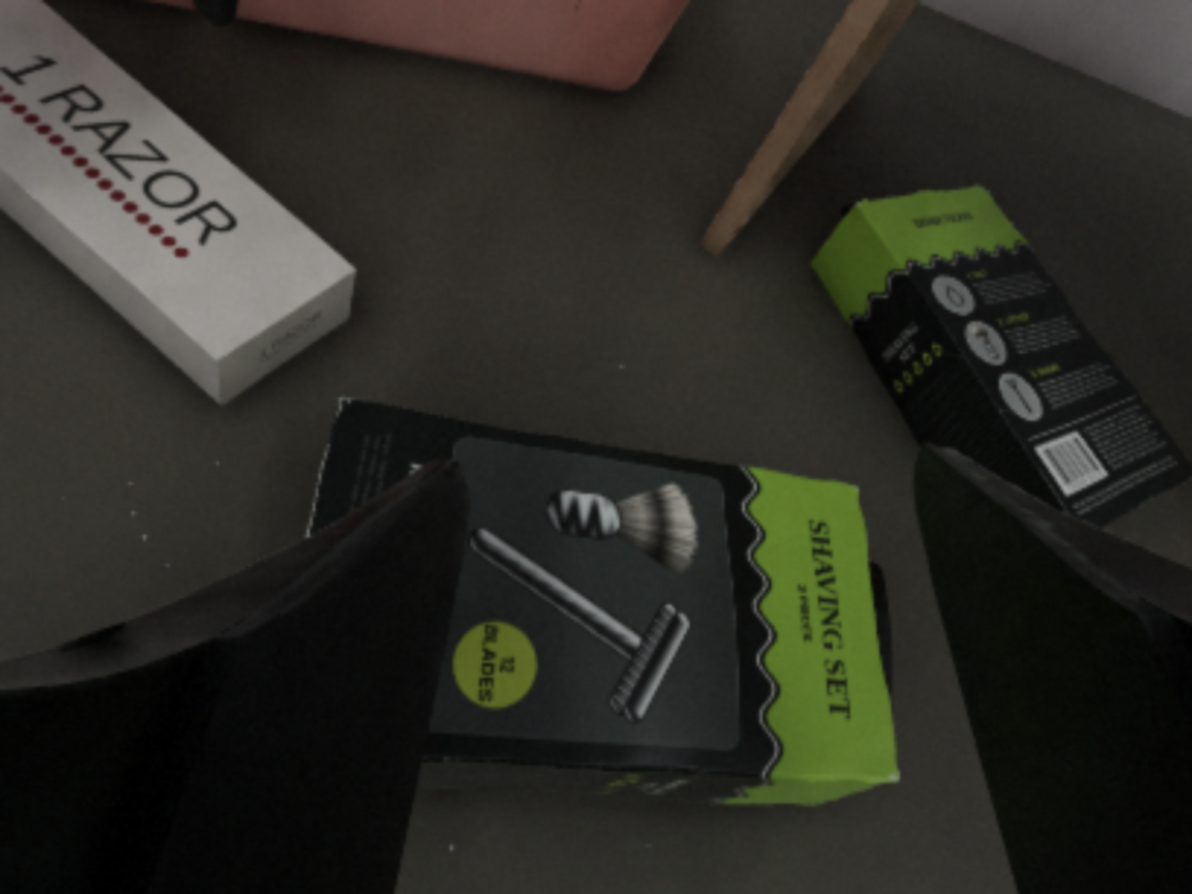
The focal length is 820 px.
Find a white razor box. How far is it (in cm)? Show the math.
Position in the image: (39, 103)
Opposite edges: (51, 251), (171, 113)
Apparent span = √((171 − 51)² + (251 − 113)²) = 183 px
Actual span ≈ 6.2 cm
Distance = focal length × actual span / apparent span = 820 × 6.2 / 183 = 27.8 cm
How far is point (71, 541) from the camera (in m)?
0.249
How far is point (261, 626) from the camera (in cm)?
8.3
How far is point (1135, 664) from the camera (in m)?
0.079
